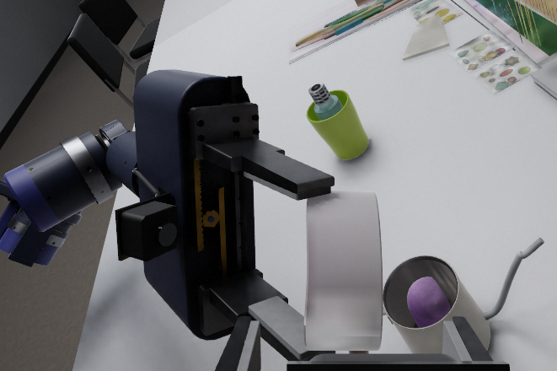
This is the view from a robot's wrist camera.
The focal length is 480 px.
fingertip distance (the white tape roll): 2.4 cm
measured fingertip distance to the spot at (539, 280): 38.4 cm
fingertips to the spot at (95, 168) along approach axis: 25.7 cm
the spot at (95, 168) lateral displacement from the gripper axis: 20.8 cm left
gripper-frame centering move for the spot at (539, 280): 20.3 cm right / 12.1 cm down
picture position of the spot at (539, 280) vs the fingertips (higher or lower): higher
